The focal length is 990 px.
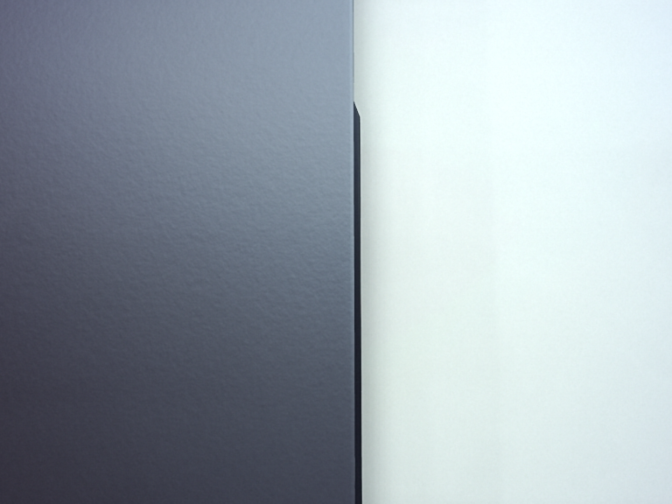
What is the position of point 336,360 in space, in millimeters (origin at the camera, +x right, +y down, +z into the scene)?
(0, 18, 162)

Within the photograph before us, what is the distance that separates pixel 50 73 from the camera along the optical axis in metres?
0.174

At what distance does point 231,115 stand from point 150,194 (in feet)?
0.064

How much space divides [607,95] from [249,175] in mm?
75

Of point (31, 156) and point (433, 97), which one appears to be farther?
point (433, 97)

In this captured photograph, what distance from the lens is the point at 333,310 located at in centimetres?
16.3

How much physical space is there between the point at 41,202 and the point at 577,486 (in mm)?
107

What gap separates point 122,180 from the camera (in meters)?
0.170

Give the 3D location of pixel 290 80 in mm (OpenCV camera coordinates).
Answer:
(-8, -30, 172)

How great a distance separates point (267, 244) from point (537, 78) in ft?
0.223

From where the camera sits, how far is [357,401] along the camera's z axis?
16.1 cm

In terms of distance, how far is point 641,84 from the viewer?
0.195 m

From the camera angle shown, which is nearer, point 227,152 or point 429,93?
point 227,152

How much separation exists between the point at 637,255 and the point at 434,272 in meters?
0.038

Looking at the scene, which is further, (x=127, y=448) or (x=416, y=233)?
(x=416, y=233)

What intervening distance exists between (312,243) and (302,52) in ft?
0.112

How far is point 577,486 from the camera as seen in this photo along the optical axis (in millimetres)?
179

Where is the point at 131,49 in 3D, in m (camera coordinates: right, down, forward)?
(-0.036, -0.036, 0.175)

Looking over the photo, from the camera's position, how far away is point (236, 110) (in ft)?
0.563

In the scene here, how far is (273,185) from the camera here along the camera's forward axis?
0.168 meters

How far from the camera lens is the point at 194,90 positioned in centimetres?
17.3
